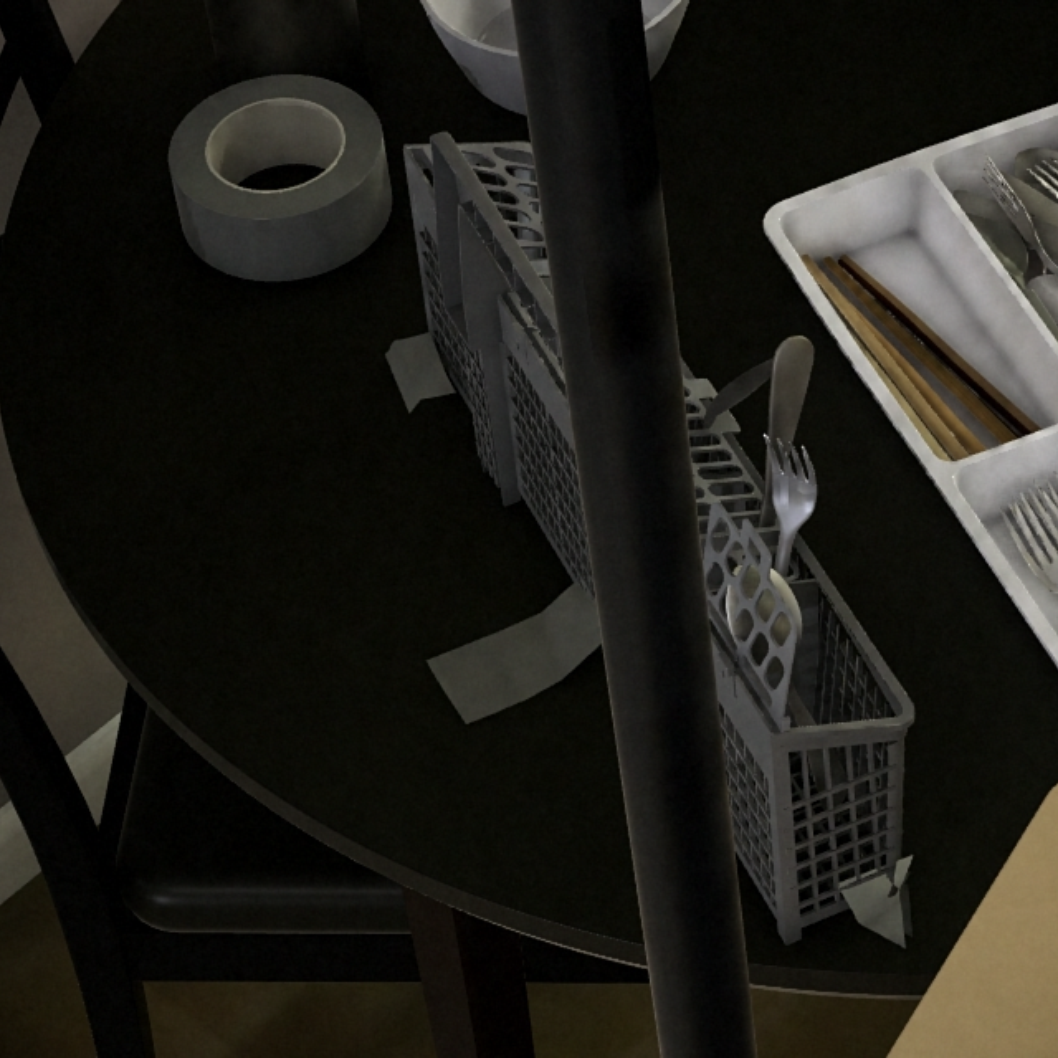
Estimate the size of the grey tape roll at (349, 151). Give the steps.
Actual size ≈ 12.0 cm
Edges: (175, 199), (386, 157)
Apparent size = √((386 − 175)² + (199 − 157)²) = 215 px
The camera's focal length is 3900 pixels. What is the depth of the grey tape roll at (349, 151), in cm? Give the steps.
Depth = focal length × actual size / apparent size = 3900 × 12.0 / 215 = 217.7 cm
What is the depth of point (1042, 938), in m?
1.541
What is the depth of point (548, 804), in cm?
192.8
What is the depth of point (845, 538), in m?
2.039
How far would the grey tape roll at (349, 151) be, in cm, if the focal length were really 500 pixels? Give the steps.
Depth = focal length × actual size / apparent size = 500 × 12.0 / 215 = 27.9 cm
